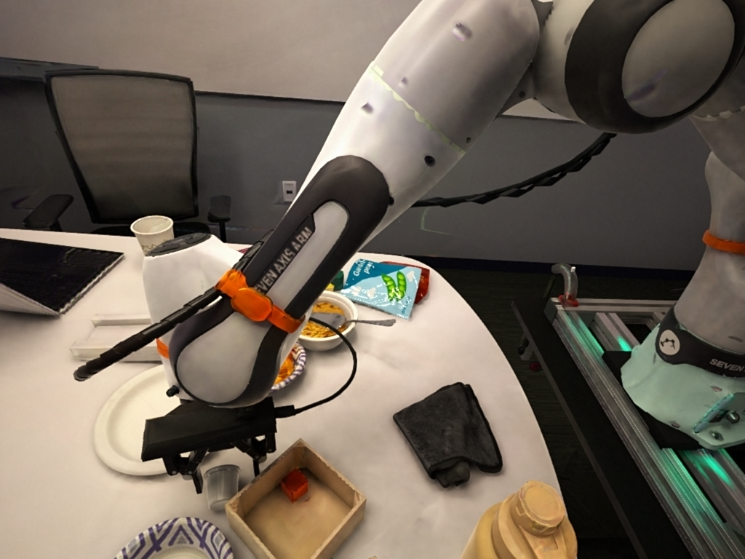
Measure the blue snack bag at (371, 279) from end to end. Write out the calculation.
Real size ~ 17.4 cm
Opposite edges: (348, 272), (415, 294)
Size in pixels = sqrt((415 - 348)**2 + (294 - 272)**2) = 71 px
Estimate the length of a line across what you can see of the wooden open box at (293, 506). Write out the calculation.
Real size ~ 14.1 cm
Opposite edges: (262, 471), (334, 553)
Size in pixels = sqrt((334 - 262)**2 + (553 - 471)**2) = 109 px
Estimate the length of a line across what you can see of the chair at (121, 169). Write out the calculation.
Real size ~ 61.8 cm
Opposite edges: (121, 69), (121, 224)
Size in pixels = 224 - 69 = 155 px
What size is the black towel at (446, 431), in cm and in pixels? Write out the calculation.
Real size ~ 14.6 cm
Opposite edges: (428, 396), (469, 474)
Size in pixels = sqrt((469 - 428)**2 + (474 - 396)**2) = 88 px
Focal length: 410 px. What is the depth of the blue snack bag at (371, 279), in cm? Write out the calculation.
Depth = focal length * real size / size in pixels = 410 * 17.4 / 71 = 100.5 cm
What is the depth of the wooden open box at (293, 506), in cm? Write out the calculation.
Depth = focal length * real size / size in pixels = 410 * 14.1 / 109 = 53.0 cm
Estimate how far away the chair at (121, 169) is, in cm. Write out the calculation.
Depth = focal length * real size / size in pixels = 410 * 61.8 / 155 = 163.5 cm
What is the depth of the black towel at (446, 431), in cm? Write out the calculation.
Depth = focal length * real size / size in pixels = 410 * 14.6 / 88 = 68.0 cm
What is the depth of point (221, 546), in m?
0.51
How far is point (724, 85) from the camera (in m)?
0.33
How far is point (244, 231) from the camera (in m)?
2.30
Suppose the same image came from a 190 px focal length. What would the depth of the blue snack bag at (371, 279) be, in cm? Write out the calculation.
Depth = focal length * real size / size in pixels = 190 * 17.4 / 71 = 46.6 cm
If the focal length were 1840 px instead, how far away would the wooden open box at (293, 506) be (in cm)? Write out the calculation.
Depth = focal length * real size / size in pixels = 1840 * 14.1 / 109 = 238.0 cm
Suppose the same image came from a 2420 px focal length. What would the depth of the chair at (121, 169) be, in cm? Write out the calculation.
Depth = focal length * real size / size in pixels = 2420 * 61.8 / 155 = 964.9 cm
